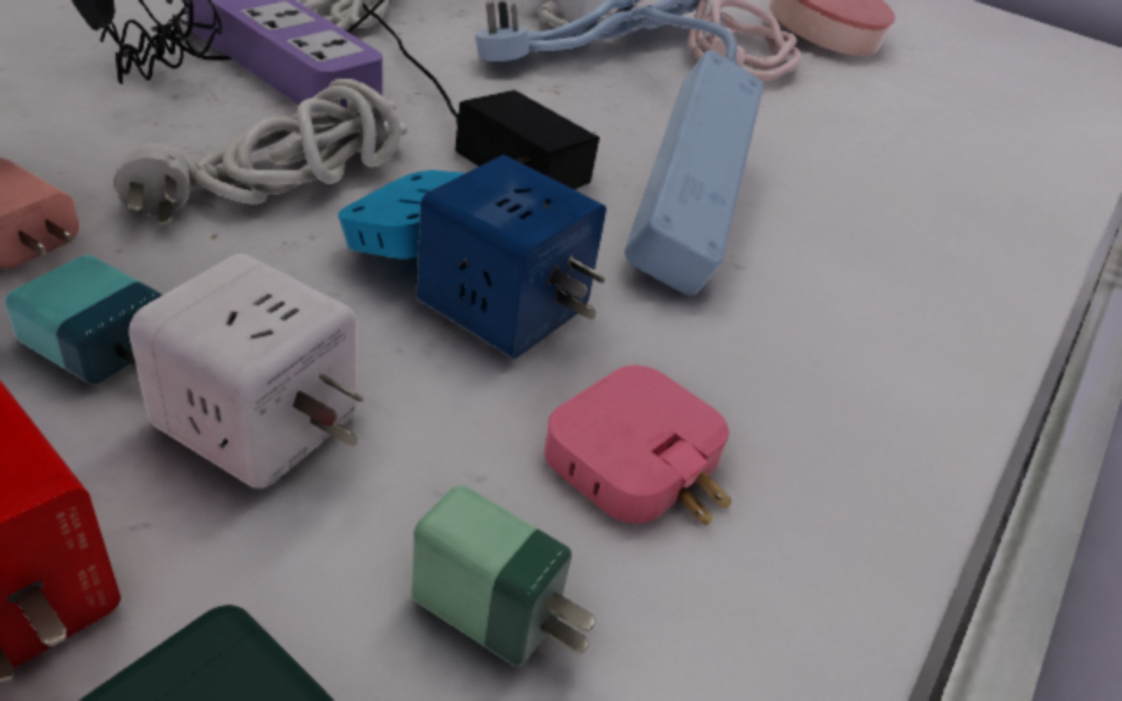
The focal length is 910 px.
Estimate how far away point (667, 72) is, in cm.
67.5
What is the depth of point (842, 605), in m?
0.330
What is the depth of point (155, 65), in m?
0.574
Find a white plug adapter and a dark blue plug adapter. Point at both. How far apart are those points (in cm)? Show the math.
White plug adapter: pixel (263, 333), depth ≈ 31.3 cm
Dark blue plug adapter: pixel (516, 246), depth ≈ 37.1 cm
Difference in the image plane ≈ 9.2 cm
Depth difference = 37.1 - 31.3 = 5.8 cm
Total distance = √(difference in the image plane² + depth difference²) = √(9.2² + 5.8²) = 10.9 cm
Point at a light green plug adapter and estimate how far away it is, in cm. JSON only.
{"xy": [493, 593], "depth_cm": 27.5}
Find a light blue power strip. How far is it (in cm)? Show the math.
Location: (698, 177)
Edge pixels: (655, 158), (739, 185)
Span in the image = √((739 - 655)² + (185 - 158)²) = 88 px
Actual span ≈ 4.9 cm
Distance = focal length · actual span / span in the image = 910 · 4.9 / 88 = 50.7 cm
